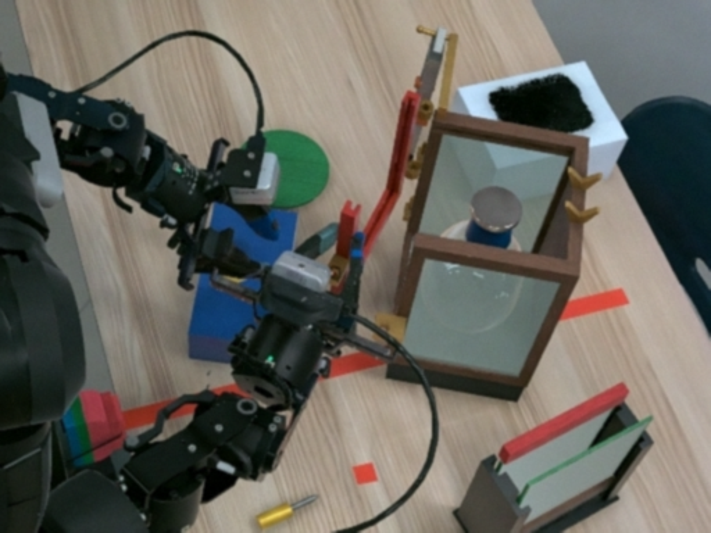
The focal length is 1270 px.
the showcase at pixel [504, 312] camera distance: 112 centimeters
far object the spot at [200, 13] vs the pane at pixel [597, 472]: the spot at [200, 13]
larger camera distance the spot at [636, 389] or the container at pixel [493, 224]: the spot at [636, 389]
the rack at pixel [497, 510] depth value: 109 centimeters
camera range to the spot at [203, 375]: 125 centimeters
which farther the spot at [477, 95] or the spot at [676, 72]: the spot at [676, 72]
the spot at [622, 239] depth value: 138 centimeters
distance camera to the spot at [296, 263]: 96 centimeters
